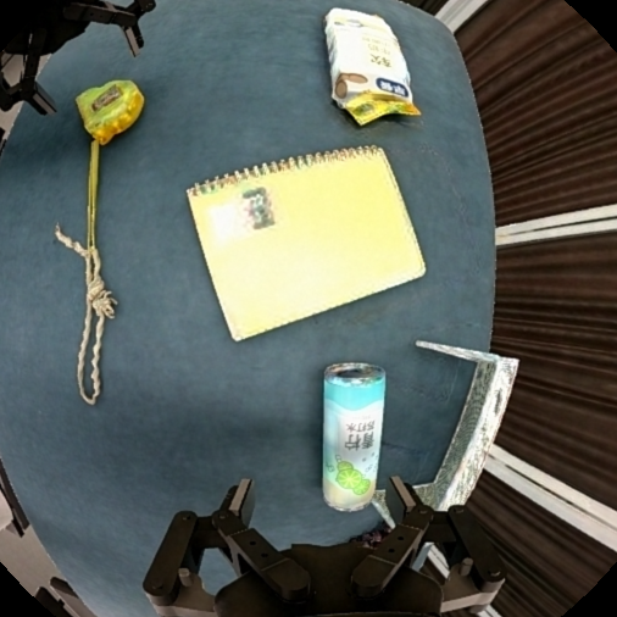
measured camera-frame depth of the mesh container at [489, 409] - 18.0 cm
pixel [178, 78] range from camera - 21.4 cm
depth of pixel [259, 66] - 23.2 cm
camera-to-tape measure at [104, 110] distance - 17.0 cm
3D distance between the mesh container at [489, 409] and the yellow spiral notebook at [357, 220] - 20.8 cm
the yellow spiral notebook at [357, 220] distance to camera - 25.4 cm
